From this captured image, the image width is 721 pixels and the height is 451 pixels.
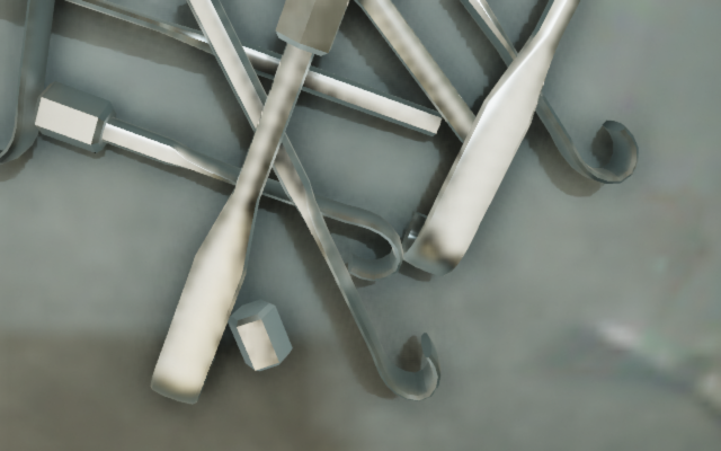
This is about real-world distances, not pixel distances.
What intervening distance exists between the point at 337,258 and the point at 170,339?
0.039 metres

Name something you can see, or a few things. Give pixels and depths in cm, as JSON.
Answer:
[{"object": "loose bolt", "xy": [69, 115], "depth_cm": 12.7}, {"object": "silver nut", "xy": [255, 338], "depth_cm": 14.2}]

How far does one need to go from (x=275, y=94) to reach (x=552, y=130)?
0.187 ft

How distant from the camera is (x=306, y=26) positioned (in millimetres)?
110

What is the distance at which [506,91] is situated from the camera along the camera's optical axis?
128 mm

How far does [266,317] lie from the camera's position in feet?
0.465

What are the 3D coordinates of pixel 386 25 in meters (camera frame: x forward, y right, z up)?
(0.122, 0.005, 0.037)

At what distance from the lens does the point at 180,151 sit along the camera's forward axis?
132 mm

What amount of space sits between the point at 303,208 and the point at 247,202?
11mm

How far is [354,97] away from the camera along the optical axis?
0.130 metres

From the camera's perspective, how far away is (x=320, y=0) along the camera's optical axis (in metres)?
0.109

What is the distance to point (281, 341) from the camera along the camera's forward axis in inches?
5.71

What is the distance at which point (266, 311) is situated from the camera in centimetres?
14.2

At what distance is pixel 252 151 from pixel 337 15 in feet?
0.094

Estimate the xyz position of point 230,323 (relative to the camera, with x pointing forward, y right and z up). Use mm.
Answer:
(144, -28, -21)

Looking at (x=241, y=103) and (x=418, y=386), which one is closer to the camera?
(x=241, y=103)
